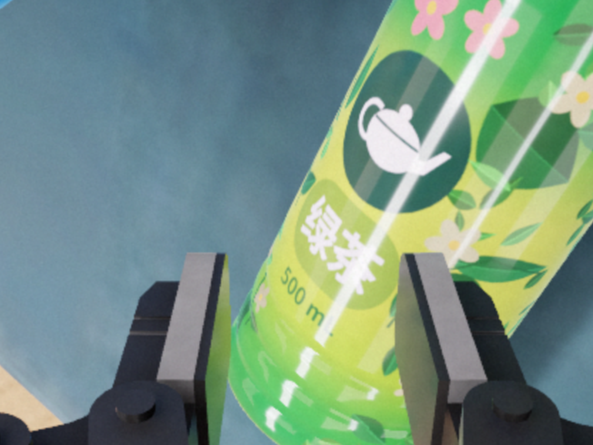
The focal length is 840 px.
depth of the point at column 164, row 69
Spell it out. Twenty-nine centimetres.
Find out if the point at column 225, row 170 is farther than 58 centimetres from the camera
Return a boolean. False
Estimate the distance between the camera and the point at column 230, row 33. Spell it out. Twenty-seven centimetres.
